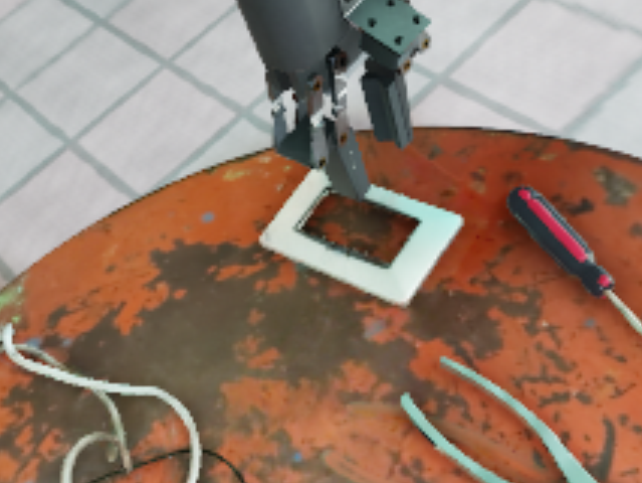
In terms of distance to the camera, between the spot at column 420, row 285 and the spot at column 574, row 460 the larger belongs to the spot at column 420, row 285.
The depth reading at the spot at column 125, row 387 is 51.2 cm.
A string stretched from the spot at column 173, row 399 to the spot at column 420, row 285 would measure 17.1 cm.
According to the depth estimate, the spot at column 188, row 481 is 46.2 cm from the camera.
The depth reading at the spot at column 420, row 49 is 49.0 cm.
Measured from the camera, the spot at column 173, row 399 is 50.1 cm away.
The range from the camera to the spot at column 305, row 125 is 46.8 cm.
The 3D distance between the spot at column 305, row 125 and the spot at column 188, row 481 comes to 21.6 cm.
